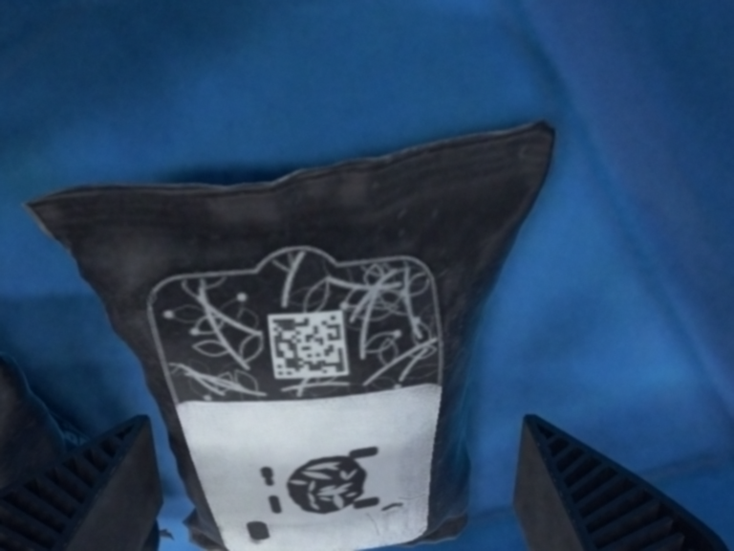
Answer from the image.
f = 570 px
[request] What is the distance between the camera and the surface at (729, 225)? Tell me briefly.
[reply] I'd say 6.9 cm.
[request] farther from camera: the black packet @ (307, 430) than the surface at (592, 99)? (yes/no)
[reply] yes
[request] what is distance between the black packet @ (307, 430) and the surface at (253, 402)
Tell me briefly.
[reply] That's roughly 1.4 cm.
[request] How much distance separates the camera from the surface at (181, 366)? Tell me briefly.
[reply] Looks like 10.8 cm.
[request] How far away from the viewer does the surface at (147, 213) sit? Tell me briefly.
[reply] About 9.5 cm from the camera.
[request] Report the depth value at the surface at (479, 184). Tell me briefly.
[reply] Maybe 10.1 cm.
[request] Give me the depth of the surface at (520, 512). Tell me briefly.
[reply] Maybe 13.2 cm.
